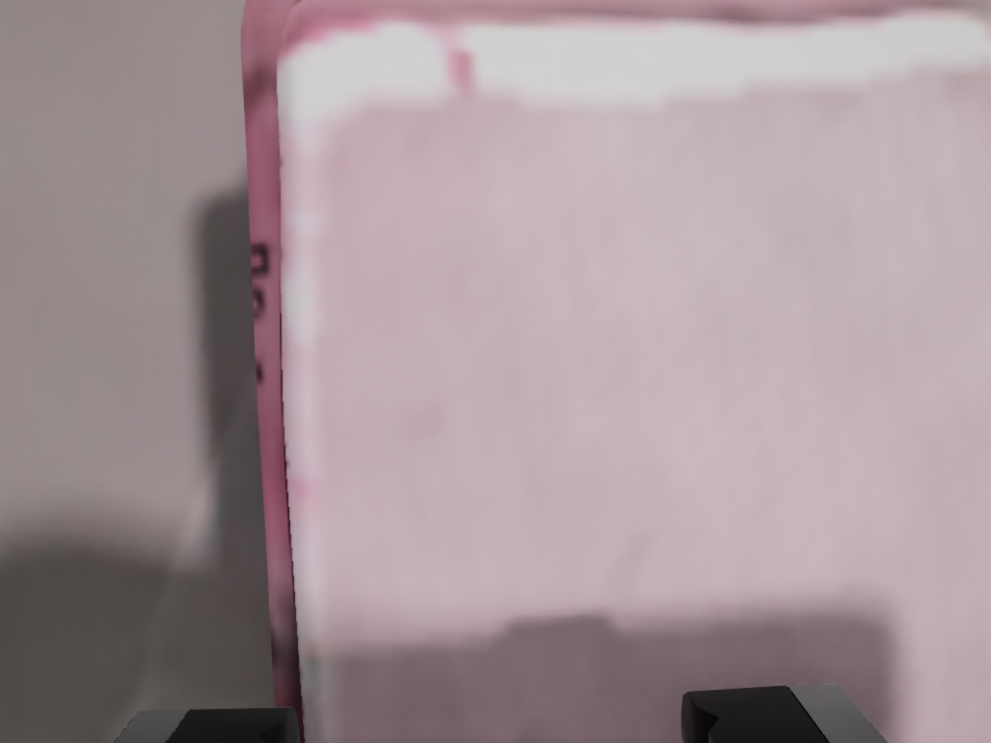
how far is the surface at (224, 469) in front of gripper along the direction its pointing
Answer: 0.149 meters
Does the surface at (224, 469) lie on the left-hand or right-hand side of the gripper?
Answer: Left
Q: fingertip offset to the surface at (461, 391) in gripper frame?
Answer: 0.004 meters left, then 0.033 meters up, then 0.035 meters forward
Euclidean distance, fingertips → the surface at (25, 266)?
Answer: 0.187 meters
